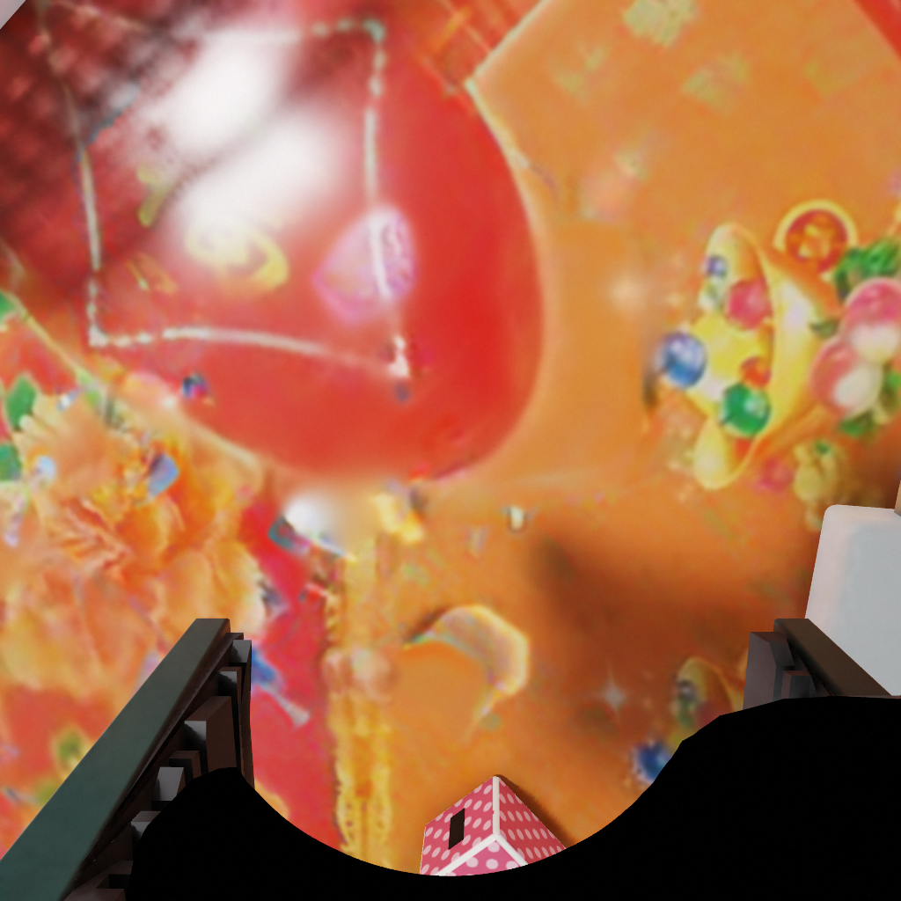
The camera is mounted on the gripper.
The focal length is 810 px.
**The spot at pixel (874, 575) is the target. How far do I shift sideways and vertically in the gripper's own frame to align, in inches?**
Right by 3.7 in / down by 0.8 in.

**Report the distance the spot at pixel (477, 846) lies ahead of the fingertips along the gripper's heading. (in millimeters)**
Around 88 mm.

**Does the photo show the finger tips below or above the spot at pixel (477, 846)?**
Above.

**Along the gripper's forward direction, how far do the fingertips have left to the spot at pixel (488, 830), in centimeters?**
Around 9.0 cm.

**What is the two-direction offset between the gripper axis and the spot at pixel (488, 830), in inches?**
Right by 0.1 in / down by 3.6 in.

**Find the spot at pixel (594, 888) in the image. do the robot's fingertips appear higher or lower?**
Higher.

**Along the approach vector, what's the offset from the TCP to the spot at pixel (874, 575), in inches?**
Around 3.6 in.

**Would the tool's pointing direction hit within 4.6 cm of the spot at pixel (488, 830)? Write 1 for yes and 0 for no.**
0

